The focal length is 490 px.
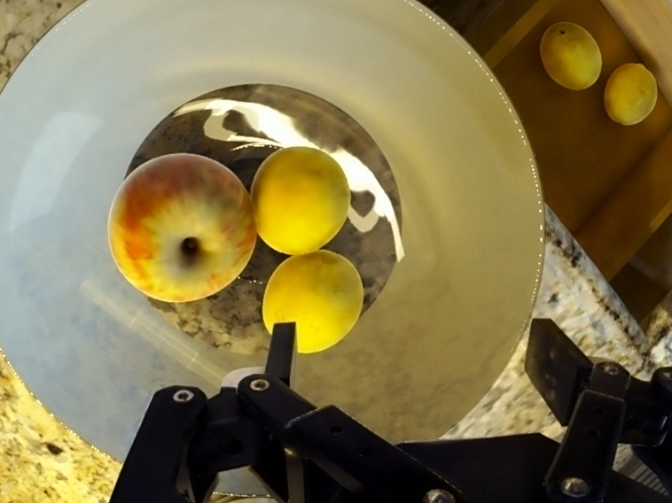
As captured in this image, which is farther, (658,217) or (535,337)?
(658,217)

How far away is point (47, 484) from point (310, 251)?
14.95 inches

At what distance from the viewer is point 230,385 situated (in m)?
0.12

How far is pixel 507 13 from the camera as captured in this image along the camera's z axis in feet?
1.28

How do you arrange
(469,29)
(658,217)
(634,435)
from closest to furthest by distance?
1. (634,435)
2. (658,217)
3. (469,29)

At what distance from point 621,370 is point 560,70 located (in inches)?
14.91

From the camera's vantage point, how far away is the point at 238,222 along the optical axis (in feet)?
0.81

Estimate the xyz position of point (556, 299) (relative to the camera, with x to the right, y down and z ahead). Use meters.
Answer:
(0.174, 0.037, 0.356)

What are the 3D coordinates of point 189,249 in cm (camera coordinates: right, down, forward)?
(-7.7, -0.1, 24.8)

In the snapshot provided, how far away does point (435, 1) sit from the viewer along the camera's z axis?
1087mm

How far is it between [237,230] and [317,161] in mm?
56

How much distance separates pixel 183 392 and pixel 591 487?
3.56 inches

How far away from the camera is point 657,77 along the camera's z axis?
451 mm

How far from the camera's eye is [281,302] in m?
0.27

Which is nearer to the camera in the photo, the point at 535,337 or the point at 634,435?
the point at 634,435

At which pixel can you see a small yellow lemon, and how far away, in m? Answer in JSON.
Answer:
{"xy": [282, 203], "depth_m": 0.250}

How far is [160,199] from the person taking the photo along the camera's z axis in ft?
0.73

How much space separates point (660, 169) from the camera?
45.8cm
